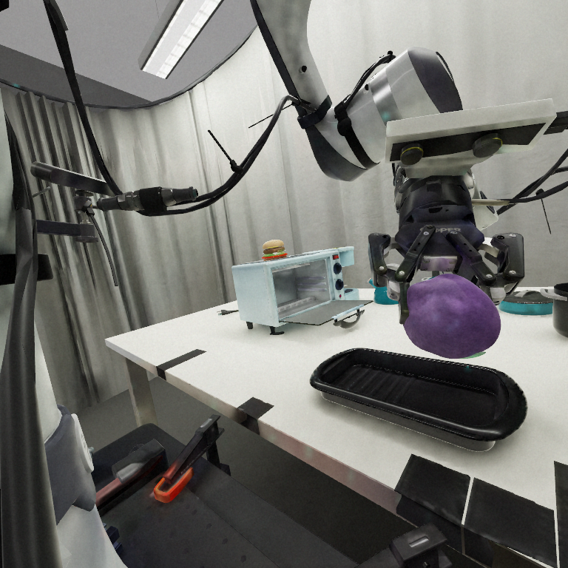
Query: If I'm looking through this camera, how far away is the teal frying pan located at x=545, y=308?
A. 29.0 cm B. 57.2 cm
Result: B. 57.2 cm
Query: Find the distance between the black ribbed baking tray located at x=356, y=377 and the light blue toaster oven located at x=265, y=296.
A. 34.0 cm B. 11.4 cm C. 58.7 cm D. 19.7 cm
Result: A. 34.0 cm
Query: With the purple rounded toy located at x=447, y=306 as zero, what's the depth of the light blue toaster oven located at x=265, y=296?
A. 83.1 cm B. 50.1 cm
Result: B. 50.1 cm
Query: Give me the depth of the black ribbed baking tray located at x=356, y=377.
A. 21.9 cm B. 43.0 cm
Result: B. 43.0 cm
Query: Determine the distance from the teal frying pan located at x=545, y=308 to the purple rounded toy located at x=447, y=306.
A. 58.8 cm B. 112.3 cm
Result: A. 58.8 cm
Query: How far does the point at x=538, y=515 lie from the point of view of this shot?
A. 19.6 cm B. 27.8 cm C. 56.0 cm D. 39.5 cm
Result: A. 19.6 cm
Query: Please report the distance between the lens and the point at x=435, y=381.
A. 38.6 cm B. 22.0 cm
Result: A. 38.6 cm
